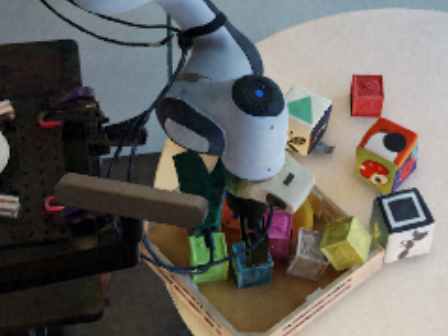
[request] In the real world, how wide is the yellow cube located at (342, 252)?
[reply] 0.08 metres
